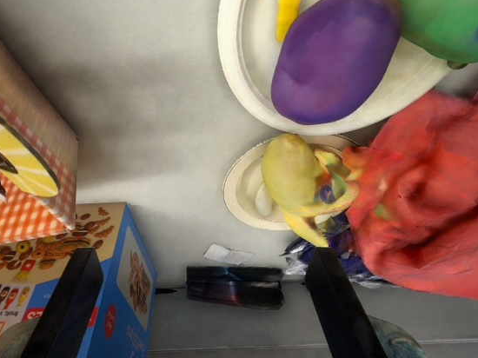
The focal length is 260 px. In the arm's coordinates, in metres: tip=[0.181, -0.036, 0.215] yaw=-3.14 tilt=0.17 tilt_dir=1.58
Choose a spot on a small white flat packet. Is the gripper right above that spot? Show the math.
Small white flat packet: at (214, 248)
Going straight down, the gripper lands at: (202, 86)
Error right in the image ≈ 0.017 m
Error up in the image ≈ -0.271 m
Image right, in the arm's axes = (cos(yaw), sin(yaw)) = (cos(-3.14), sin(-3.14)) = (-1.000, -0.002)
Image up, in the arm's axes = (-sin(yaw), cos(yaw)) = (0.002, -1.000)
Move = error right * image right + error up * image up = 0.017 * (-1.000, -0.002) + (-0.271) * (0.002, -1.000) = (-0.018, 0.271) m
Target = tip + move = (0.181, -0.036) + (-0.018, 0.271) = (0.163, 0.235) m
Length of the move = sqrt((-0.018)^2 + 0.271^2) = 0.272 m
Lined up (within 0.02 m)? 0.272 >= 0.02, so no
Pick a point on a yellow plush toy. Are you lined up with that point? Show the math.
Yellow plush toy: at (297, 187)
Going straight down, the gripper lands at: (202, 86)
Error right in the image ≈ 0.079 m
Error up in the image ≈ -0.060 m
Image right, in the arm's axes = (cos(yaw), sin(yaw)) = (cos(-3.14), sin(-3.14)) = (-1.000, -0.002)
Image up, in the arm's axes = (-sin(yaw), cos(yaw)) = (0.002, -1.000)
Move = error right * image right + error up * image up = 0.079 * (-1.000, -0.002) + (-0.060) * (0.002, -1.000) = (-0.079, 0.060) m
Target = tip + move = (0.181, -0.036) + (-0.079, 0.060) = (0.102, 0.024) m
Length of the move = sqrt((-0.079)^2 + 0.060^2) = 0.099 m
Lined up (within 0.02 m)? 0.099 >= 0.02, so no
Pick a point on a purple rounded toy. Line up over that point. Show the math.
Purple rounded toy: at (350, 17)
Going straight down, the gripper lands at: (202, 86)
Error right in the image ≈ 0.079 m
Error up in the image ≈ 0.069 m
Image right, in the arm's axes = (cos(yaw), sin(yaw)) = (cos(-3.14), sin(-3.14)) = (-1.000, -0.002)
Image up, in the arm's axes = (-sin(yaw), cos(yaw)) = (0.002, -1.000)
Move = error right * image right + error up * image up = 0.079 * (-1.000, -0.002) + 0.069 * (0.002, -1.000) = (-0.079, -0.069) m
Target = tip + move = (0.181, -0.036) + (-0.079, -0.069) = (0.102, -0.105) m
Length of the move = sqrt((-0.079)^2 + (-0.069)^2) = 0.105 m
Already lined up (within 0.02 m)? 0.105 >= 0.02, so no
